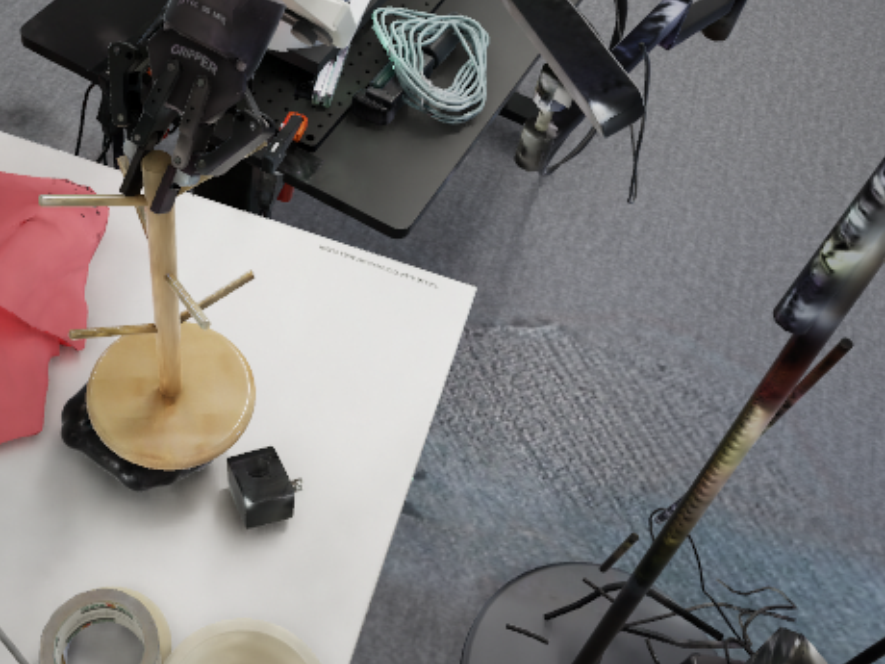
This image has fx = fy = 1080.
What's the actual width across the travel adapter at (270, 503)? Tell me briefly.
Answer:
Just about 59 mm.
Distance between the grey duct tape roll at (75, 609) and the wooden mug tree at (145, 393) please
Tell me briefly.
Answer:
219 mm or so.
